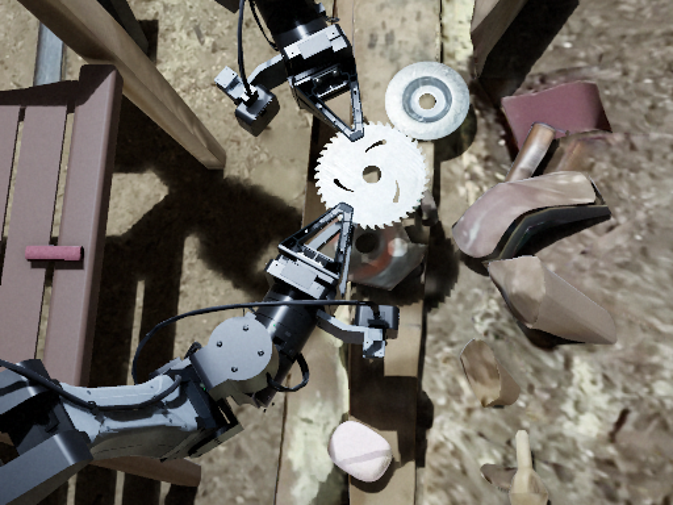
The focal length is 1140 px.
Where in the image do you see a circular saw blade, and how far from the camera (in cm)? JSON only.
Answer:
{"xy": [376, 199], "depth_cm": 113.0}

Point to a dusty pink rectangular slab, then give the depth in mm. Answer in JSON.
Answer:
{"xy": [554, 108], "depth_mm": 1303}

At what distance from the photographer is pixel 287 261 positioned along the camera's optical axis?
108.4cm

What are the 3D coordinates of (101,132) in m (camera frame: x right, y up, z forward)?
(-0.288, 0.147, 1.400)

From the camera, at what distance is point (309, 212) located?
56.45 inches

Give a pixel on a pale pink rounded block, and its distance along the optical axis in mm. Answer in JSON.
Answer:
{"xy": [372, 453], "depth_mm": 1149}

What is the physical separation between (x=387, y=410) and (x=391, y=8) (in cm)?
46.4

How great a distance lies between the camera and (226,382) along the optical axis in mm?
987

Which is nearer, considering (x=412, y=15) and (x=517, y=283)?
(x=517, y=283)

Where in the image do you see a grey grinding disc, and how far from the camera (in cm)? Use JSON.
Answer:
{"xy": [456, 112], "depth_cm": 126.4}

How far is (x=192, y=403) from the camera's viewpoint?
1049 millimetres

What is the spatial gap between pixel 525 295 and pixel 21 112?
2.224 feet

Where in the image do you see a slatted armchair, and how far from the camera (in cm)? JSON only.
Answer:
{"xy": [24, 305], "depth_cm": 134.4}

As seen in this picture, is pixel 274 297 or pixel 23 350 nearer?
pixel 274 297

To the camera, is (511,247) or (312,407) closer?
(511,247)

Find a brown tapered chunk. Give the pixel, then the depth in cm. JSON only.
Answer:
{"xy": [535, 304], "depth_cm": 116.9}

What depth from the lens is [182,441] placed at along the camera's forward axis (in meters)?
1.014

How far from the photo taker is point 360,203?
1.130 m

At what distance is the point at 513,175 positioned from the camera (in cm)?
125.6

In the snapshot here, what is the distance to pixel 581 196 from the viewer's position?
1230mm

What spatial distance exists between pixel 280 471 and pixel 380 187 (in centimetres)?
39.3

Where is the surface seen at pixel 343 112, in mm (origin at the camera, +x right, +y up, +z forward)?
(9, 180, 1470)

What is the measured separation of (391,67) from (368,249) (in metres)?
0.215
